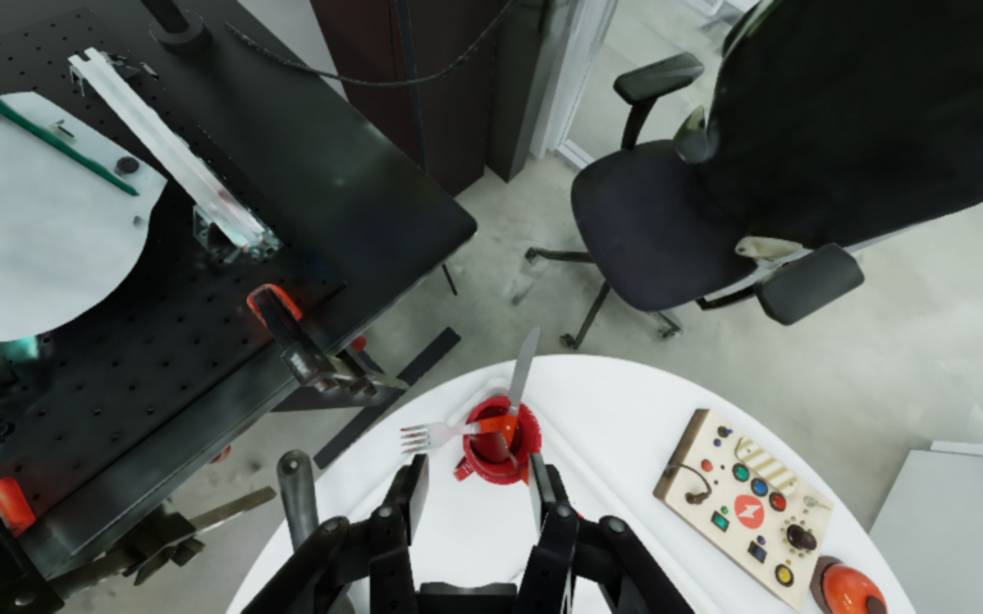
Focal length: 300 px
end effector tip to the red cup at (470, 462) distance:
180 millimetres
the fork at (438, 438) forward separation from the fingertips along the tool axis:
132 millimetres
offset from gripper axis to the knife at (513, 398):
right 33 millimetres, then down 39 millimetres
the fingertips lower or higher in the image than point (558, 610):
higher
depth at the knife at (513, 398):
346 millimetres
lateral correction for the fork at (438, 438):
left
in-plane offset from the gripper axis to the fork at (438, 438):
left 47 millimetres, then down 62 millimetres
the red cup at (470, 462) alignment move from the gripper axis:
left 16 millimetres, then down 101 millimetres
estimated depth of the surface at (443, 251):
302 millimetres
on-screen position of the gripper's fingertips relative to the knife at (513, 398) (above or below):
below
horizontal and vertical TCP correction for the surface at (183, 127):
left 305 millimetres, then up 252 millimetres
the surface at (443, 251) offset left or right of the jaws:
left 42 millimetres
